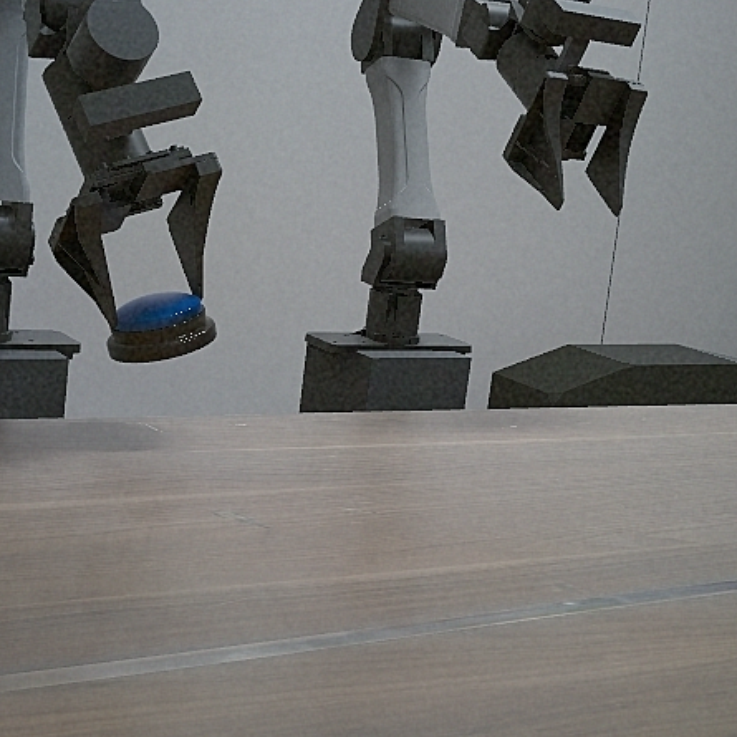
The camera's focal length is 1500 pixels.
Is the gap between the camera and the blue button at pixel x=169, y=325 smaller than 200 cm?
yes

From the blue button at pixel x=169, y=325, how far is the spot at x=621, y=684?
50.5 cm

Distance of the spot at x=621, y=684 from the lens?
81.7 cm

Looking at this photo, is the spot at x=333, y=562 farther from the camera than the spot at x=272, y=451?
no

